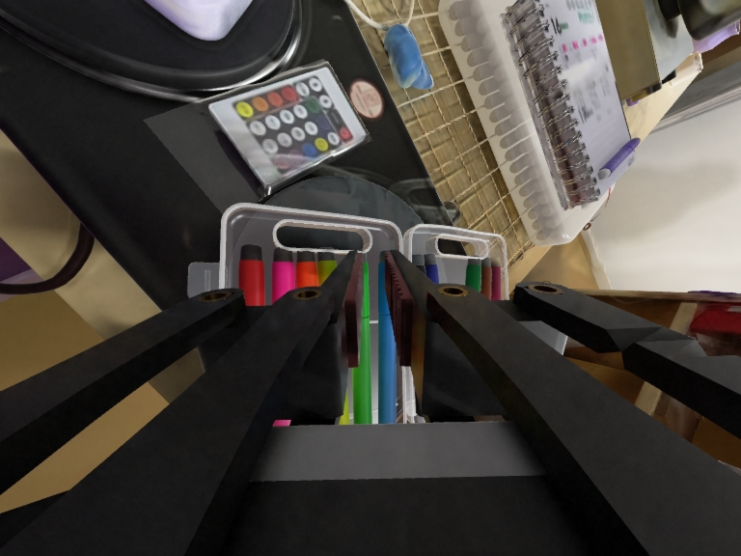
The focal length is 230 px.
**Follow the gripper's pointing line: does it get within 1.6 inches of the white remote control?
(A) Yes (B) No**
(B)

**tcp to the white remote control along the approach axis, how far
(A) 0.7 inches (B) 1.2 inches**
(B)

**Find the left/right offset of the spot at x=345, y=187 relative to the tips of the gripper.**
0.7 inches to the left

**To center the gripper on the white spiral notebook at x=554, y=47, go left or right?
(A) right (B) left**
(A)

**I'm trying to aim at the white rectangular container at x=497, y=112 — tell me the sideways and up/down shift.
(A) 5.4 inches to the left and 5.3 inches down (B) 5.4 inches to the right and 5.3 inches down (C) 5.4 inches to the right and 5.3 inches up (D) 5.4 inches to the left and 5.3 inches up**
(C)

